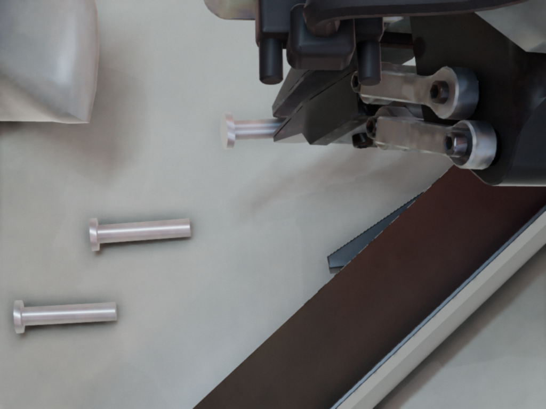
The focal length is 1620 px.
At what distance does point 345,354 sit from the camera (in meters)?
0.433

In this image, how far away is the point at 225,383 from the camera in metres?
0.434

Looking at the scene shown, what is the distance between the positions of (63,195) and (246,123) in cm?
8.3

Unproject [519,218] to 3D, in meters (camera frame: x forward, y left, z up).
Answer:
(0.438, -0.067, -0.004)

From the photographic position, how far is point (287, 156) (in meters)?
0.497

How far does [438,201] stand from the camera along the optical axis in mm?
441

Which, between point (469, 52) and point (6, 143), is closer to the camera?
point (469, 52)

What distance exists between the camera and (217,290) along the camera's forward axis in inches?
19.25

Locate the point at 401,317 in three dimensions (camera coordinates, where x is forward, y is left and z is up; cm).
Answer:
(43.4, -3.4, -3.0)

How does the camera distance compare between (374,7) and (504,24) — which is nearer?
(374,7)

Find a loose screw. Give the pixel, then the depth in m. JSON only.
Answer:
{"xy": [226, 130], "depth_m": 0.439}

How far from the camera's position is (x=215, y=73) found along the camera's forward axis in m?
0.504

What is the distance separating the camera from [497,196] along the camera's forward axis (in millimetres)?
440

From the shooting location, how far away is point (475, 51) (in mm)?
339

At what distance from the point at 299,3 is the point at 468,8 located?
34 millimetres

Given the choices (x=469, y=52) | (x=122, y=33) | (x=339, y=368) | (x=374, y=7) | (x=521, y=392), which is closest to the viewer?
(x=374, y=7)

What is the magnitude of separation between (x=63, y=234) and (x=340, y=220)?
85mm

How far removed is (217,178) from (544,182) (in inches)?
6.96
